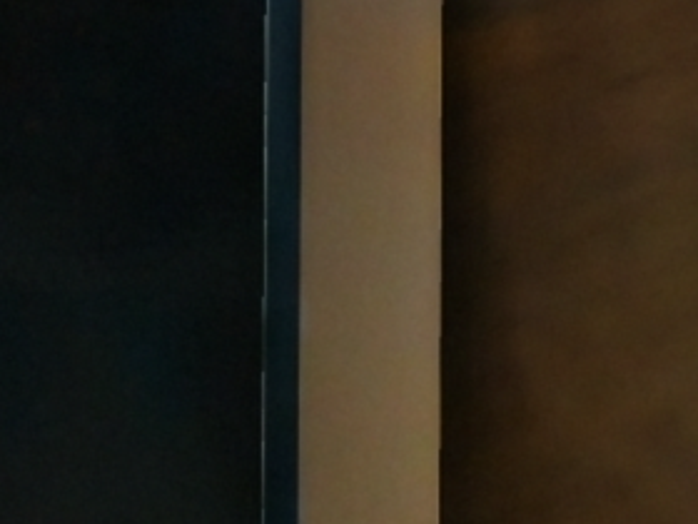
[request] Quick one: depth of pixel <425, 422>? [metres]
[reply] 0.113 m
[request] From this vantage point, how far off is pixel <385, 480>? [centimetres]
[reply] 9.9 cm
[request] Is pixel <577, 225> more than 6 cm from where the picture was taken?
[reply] yes
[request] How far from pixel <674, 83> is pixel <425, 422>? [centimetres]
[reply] 2.8 cm
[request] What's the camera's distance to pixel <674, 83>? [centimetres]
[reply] 12.1 cm
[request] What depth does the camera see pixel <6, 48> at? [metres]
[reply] 0.133 m
